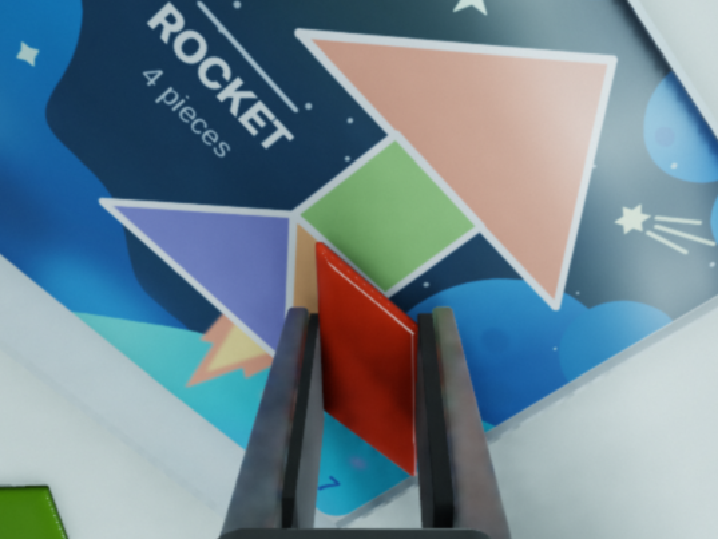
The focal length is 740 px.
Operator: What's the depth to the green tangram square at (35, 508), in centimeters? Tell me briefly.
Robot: Along the camera's viewing axis, the green tangram square at (35, 508) is 24.3 centimeters out.
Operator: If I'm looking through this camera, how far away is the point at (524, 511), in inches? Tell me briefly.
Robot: Relative to the camera, the point at (524, 511) sits at a depth of 9.6 inches.
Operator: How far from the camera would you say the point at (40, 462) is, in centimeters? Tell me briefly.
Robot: The range from the camera to the point at (40, 462) is 23.8 centimeters.
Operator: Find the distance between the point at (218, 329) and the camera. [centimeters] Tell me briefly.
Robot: In this image, the depth of the point at (218, 329) is roughly 18.2 centimeters.
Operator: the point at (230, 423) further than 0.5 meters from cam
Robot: no
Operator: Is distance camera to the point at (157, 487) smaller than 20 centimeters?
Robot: no
